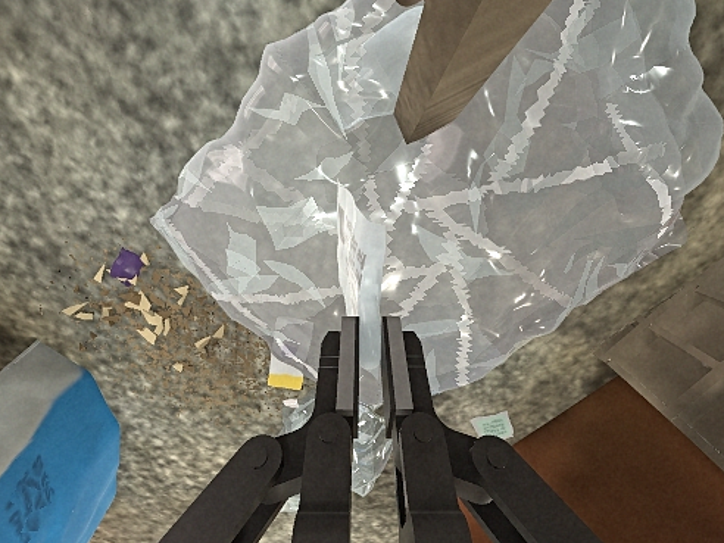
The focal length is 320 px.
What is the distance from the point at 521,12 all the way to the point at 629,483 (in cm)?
37.5

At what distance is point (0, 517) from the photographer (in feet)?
0.82

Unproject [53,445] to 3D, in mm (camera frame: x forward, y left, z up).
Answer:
(303, 294, -166)

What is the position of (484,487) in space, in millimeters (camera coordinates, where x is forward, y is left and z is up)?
(83, -31, -55)

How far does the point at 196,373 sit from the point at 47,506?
6.42 inches

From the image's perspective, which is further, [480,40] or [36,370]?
[36,370]

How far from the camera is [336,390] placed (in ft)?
0.34

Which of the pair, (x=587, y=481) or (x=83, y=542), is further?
(x=83, y=542)

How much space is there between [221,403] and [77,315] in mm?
170

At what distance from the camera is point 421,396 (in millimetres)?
102

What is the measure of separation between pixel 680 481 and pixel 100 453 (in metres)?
0.56

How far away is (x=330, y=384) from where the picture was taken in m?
0.10

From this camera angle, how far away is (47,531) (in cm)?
29.3

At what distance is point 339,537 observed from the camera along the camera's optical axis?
0.07 meters

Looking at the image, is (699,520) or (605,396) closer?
(699,520)

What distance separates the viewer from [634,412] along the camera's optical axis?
0.32 meters

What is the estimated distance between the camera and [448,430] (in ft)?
0.31
